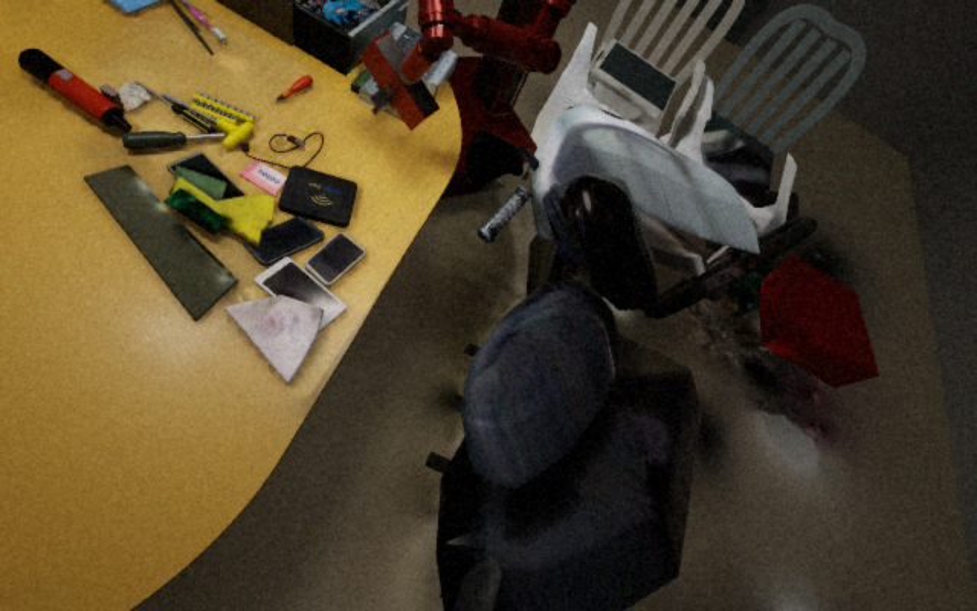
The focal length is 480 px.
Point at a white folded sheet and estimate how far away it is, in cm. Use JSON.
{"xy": [266, 329], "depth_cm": 75.6}
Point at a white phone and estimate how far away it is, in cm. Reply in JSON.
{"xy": [295, 286], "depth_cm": 81.4}
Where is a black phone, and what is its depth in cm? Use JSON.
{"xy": [298, 235], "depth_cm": 85.7}
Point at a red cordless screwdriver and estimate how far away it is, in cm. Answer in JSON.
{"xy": [106, 103], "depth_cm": 81.6}
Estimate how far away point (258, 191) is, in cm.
88.4
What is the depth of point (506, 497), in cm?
100.5
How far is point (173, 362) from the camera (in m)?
0.707
